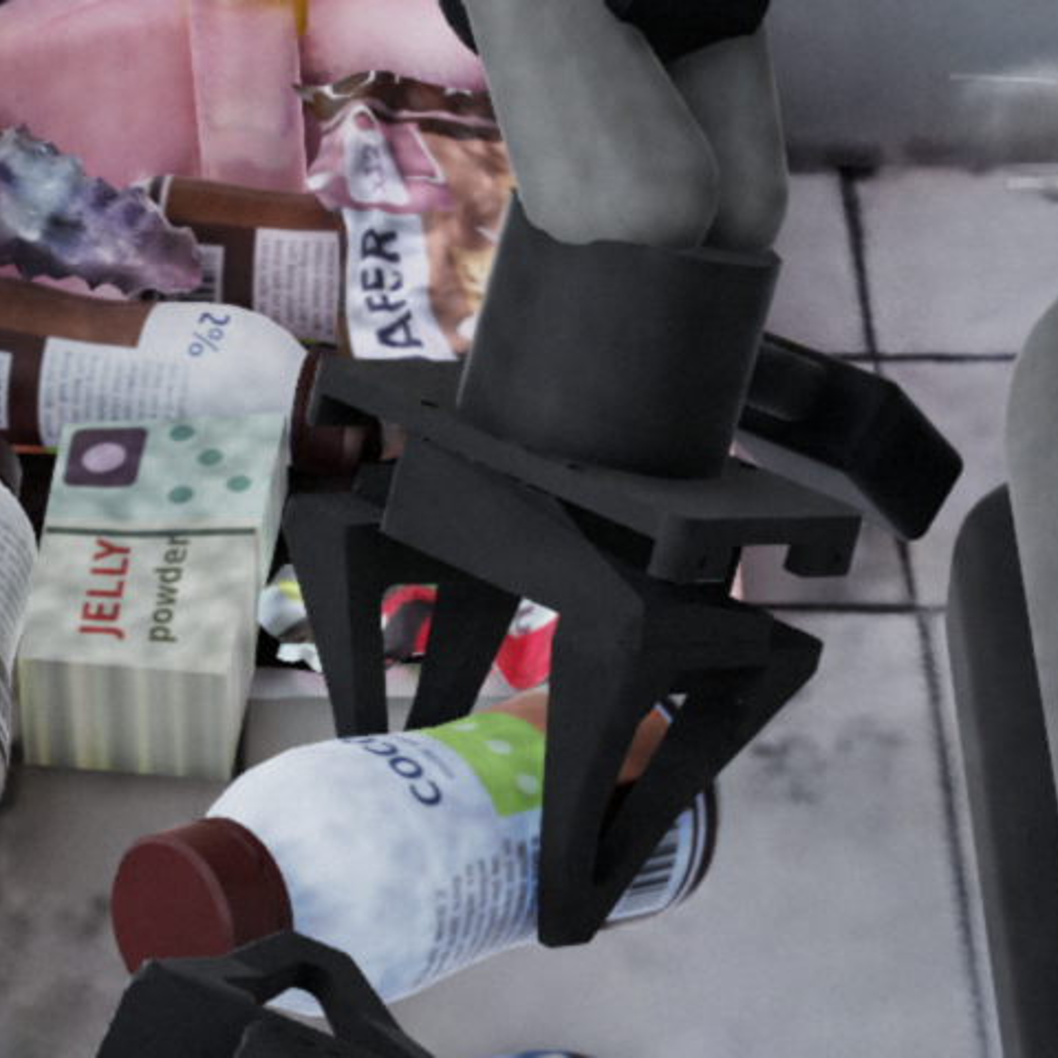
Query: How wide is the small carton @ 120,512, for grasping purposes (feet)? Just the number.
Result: 0.2
